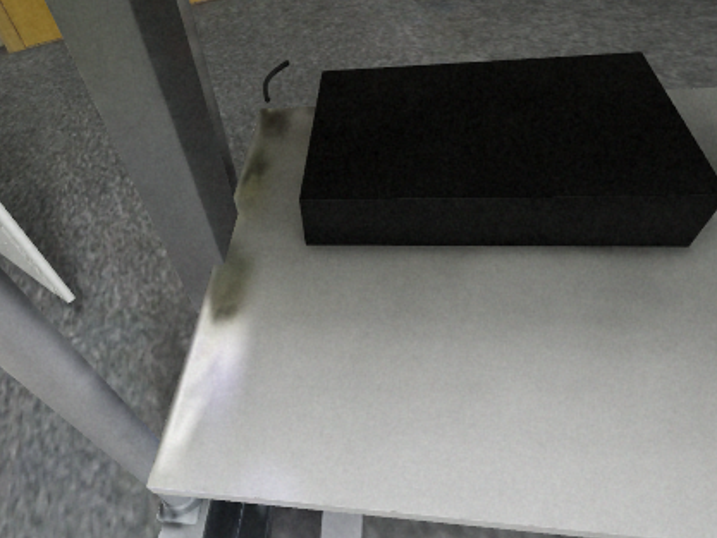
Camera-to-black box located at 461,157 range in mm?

499 millimetres.

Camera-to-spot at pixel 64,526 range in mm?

618 millimetres.

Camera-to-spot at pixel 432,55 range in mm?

1475 millimetres.

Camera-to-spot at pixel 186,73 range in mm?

400 millimetres.

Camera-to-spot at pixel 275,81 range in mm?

1429 millimetres.

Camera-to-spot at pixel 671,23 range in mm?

1517 millimetres.

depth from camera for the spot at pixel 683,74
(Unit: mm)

1341 millimetres.

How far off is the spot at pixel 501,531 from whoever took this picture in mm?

633 millimetres.

